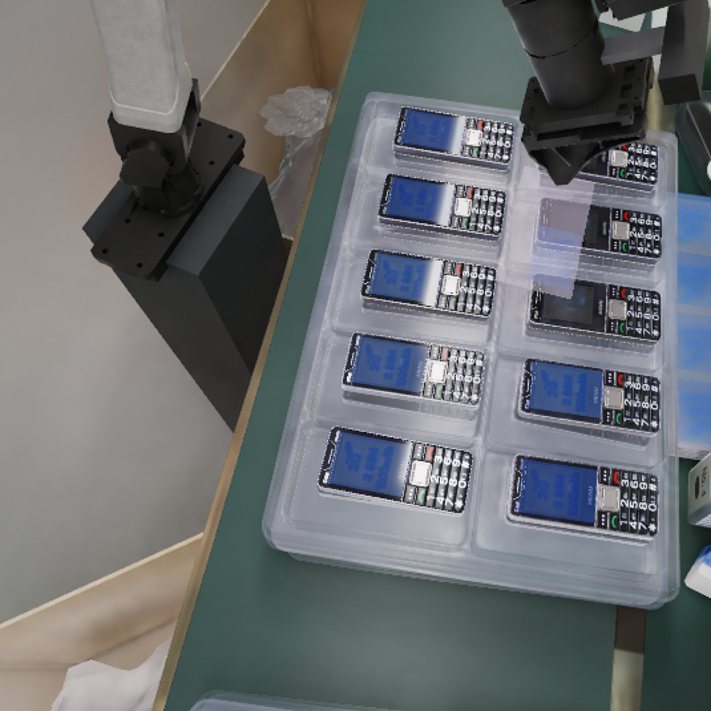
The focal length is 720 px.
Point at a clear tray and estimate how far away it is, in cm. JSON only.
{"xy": [415, 542], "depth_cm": 54.3}
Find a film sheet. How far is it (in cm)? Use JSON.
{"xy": [569, 210], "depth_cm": 67.9}
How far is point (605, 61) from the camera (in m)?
0.542
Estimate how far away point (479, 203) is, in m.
0.679
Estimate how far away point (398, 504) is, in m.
0.562
